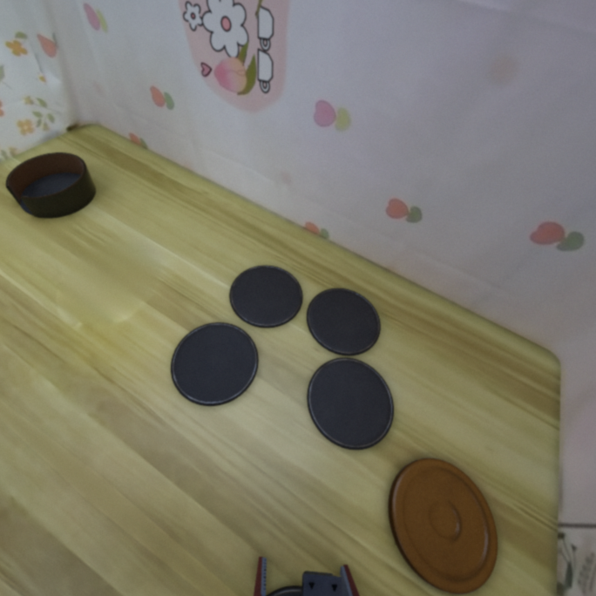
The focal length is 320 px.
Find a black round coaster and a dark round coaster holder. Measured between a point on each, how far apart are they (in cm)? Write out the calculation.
Black round coaster: at (214, 363), depth ≈ 41.3 cm
Dark round coaster holder: at (57, 195), depth ≈ 51.0 cm
Offset across the image ≈ 36.4 cm
Depth offset = 51.0 − 41.3 = 9.7 cm
Distance = √(offset across the image² + depth offset²) = √(36.4² + 9.7²) = 37.7 cm
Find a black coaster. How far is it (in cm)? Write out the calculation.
Position in the image: (346, 408)
Opposite edges: (321, 433), (379, 374)
Size in pixels = √((379 − 321)² + (433 − 374)²) = 83 px
Physical size ≈ 10.9 cm
Distance = focal length × physical size ÷ size in pixels = 320 × 10.9 ÷ 83 = 42.0 cm
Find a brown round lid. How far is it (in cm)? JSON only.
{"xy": [430, 492], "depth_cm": 34.8}
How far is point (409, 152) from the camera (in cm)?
39.0
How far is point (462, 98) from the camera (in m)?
0.33
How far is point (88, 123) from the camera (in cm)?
70.6
